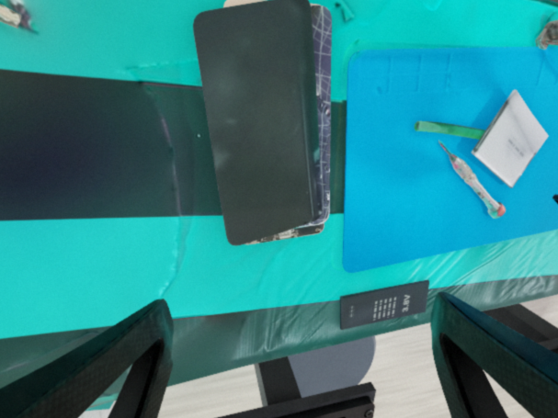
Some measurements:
forward distance from the jaw tips along the gripper's pointing direction to the spot at pixel [411, 56] = 19.5 centimeters
fingertips nearer the silver battery at [512, 152] or the black phone battery at [353, 315] = the black phone battery
sideways offset of the green plastic spudger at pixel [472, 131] from fingertips = right: 15.5 centimeters
delta to the black phone at [274, 111] (gripper frame) = left: 1.5 centimeters, up: 4.1 centimeters, forward: 14.1 centimeters
distance, fingertips to the red capped silver screwdriver at [467, 175] = 25.6 centimeters
the spot at pixel [411, 56] alignment move from the gripper's centerline = right: 9.0 centimeters, up: 7.4 centimeters
